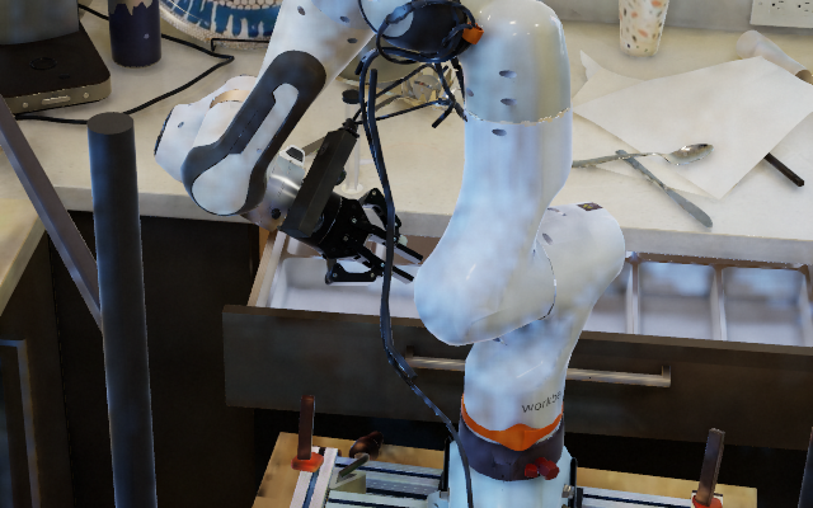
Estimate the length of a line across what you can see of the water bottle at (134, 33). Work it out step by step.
Actual span ≈ 7.7 cm
Opposite edges: (109, 35), (161, 32)
Apparent span = √((161 - 109)² + (35 - 32)²) = 52 px
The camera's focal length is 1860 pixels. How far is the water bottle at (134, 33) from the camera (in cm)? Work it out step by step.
Distance = focal length × actual span / apparent span = 1860 × 7.7 / 52 = 275.4 cm
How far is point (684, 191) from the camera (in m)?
2.538
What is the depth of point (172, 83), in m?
2.775
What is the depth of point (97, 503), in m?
2.835
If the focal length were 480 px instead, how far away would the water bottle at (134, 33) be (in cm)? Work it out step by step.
Distance = focal length × actual span / apparent span = 480 × 7.7 / 52 = 71.1 cm
